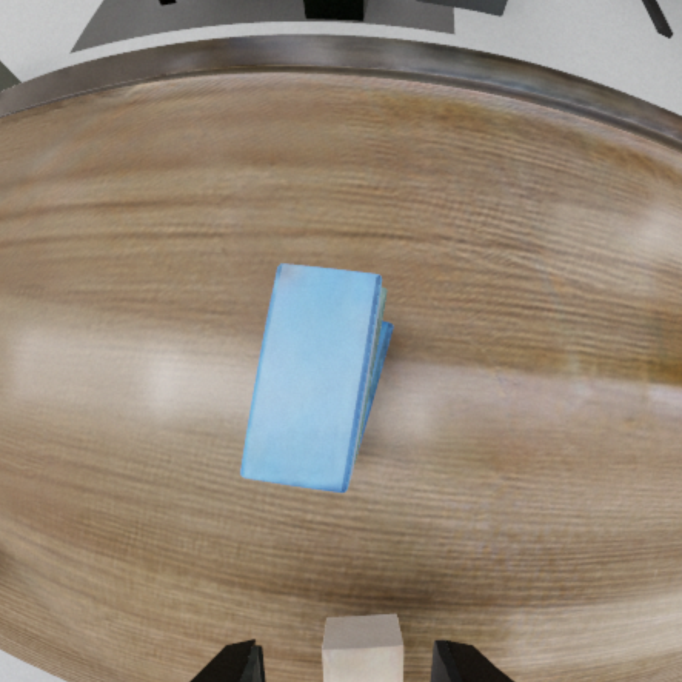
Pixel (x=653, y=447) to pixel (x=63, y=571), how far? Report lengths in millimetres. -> about 346 mm
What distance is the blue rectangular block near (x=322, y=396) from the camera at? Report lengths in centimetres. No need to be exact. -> about 11 cm
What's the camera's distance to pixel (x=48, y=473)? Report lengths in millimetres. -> about 195 mm
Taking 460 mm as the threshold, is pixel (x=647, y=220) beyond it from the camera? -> no
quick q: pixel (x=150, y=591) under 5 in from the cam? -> no
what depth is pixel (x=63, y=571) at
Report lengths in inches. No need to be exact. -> about 7 in
